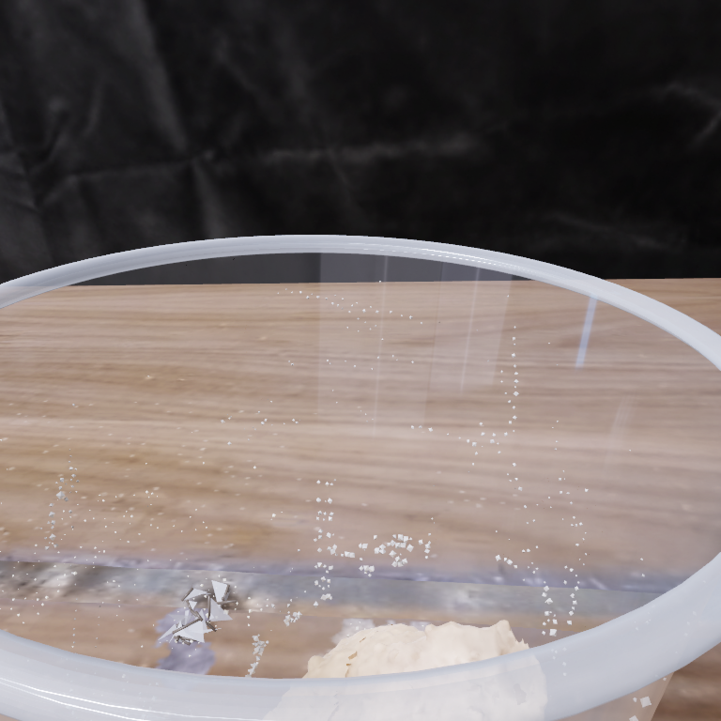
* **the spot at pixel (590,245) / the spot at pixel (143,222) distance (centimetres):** 29
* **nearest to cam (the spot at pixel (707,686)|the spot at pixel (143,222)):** spot at pixel (707,686)
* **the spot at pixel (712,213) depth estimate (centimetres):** 44
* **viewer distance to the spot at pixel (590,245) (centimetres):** 45
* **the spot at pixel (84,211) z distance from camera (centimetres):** 47
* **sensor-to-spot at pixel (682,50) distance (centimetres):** 40
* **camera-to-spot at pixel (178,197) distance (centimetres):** 46
